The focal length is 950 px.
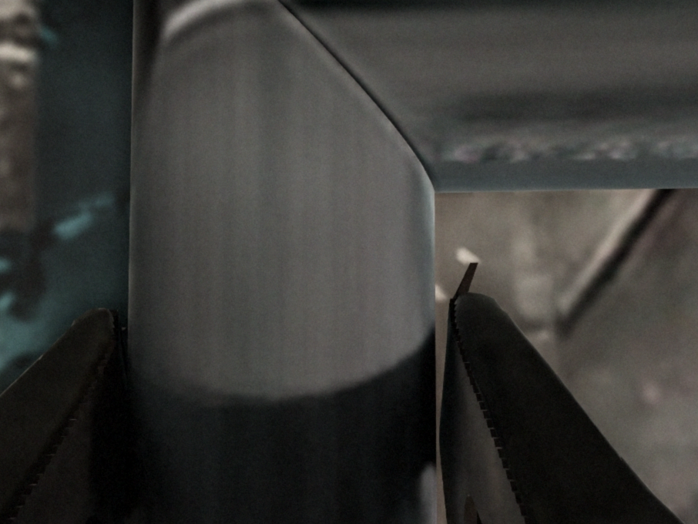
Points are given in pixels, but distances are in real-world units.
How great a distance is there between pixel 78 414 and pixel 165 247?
15mm

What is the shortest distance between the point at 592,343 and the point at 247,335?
0.055m

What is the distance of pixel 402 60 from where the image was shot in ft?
0.248

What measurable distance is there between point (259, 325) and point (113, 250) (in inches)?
1.82

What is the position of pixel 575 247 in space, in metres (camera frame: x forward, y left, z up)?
(0.114, -0.027, 0.002)

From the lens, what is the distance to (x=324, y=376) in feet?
0.241

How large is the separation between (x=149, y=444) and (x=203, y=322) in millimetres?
11

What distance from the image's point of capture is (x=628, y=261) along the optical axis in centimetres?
11.4

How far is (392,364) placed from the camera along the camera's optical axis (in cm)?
7.7

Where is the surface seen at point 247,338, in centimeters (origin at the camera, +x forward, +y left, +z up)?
(7.3, 0.8, -0.6)

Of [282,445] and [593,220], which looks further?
[593,220]

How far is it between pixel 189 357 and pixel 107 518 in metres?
0.019

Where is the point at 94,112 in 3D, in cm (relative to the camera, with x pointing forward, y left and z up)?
(11.5, 3.1, 1.8)

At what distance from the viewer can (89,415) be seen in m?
0.075

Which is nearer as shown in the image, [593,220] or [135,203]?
[135,203]

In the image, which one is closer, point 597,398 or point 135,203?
point 135,203

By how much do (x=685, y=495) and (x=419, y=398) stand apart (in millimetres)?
50

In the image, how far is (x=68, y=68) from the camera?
0.377ft

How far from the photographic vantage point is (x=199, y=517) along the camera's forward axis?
73 mm

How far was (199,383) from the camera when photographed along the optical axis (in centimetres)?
7.4

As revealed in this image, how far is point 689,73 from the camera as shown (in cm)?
7.6
